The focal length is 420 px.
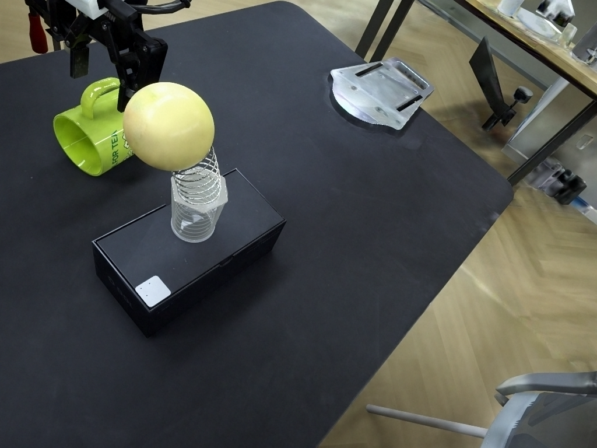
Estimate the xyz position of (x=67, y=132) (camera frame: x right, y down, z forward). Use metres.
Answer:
(-0.304, -0.121, 0.550)

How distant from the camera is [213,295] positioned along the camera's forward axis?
20.54 inches

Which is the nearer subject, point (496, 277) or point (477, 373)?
point (477, 373)

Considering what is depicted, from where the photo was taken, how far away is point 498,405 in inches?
55.44

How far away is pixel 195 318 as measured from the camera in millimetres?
498

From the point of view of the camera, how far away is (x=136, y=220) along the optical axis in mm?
462

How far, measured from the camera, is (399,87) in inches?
35.42

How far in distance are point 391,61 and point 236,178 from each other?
594 mm

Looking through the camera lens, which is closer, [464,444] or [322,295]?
[322,295]

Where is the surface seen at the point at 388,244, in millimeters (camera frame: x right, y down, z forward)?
(143, 33, 661)

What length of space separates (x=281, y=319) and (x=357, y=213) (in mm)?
233

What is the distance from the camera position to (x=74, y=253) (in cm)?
49.6

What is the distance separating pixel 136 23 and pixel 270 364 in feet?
1.332

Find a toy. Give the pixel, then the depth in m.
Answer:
[168, 120], 0.319 m

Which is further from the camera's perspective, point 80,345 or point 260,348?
point 260,348

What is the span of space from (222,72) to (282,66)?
13.4 centimetres

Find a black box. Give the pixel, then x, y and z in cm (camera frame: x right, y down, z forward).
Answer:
(139, 263), at (-16.6, 4.2, 43.3)

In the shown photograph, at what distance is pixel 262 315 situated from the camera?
527 millimetres

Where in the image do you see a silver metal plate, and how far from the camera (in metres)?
(361, 101), 0.827 metres

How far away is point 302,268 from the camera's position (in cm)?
58.6
